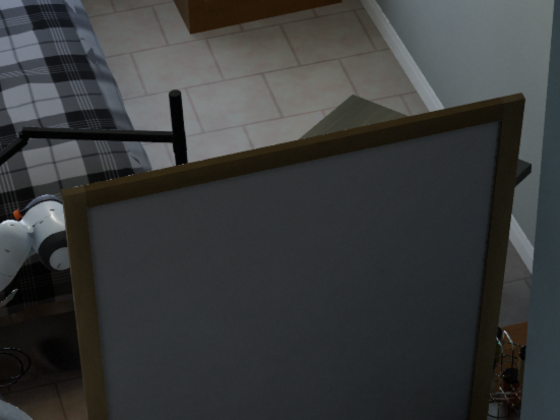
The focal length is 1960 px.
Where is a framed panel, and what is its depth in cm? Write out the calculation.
Location: (252, 311)
Edge pixels: (81, 366), (504, 277)
Apparent size = √((504 - 81)² + (366 - 277)²) = 432 px
Physical size ≈ 90.6 cm
Distance = focal length × physical size / apparent size = 1960 × 90.6 / 432 = 411.1 cm
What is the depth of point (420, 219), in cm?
392.7
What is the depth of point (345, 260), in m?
3.969
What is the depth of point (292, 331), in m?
4.091
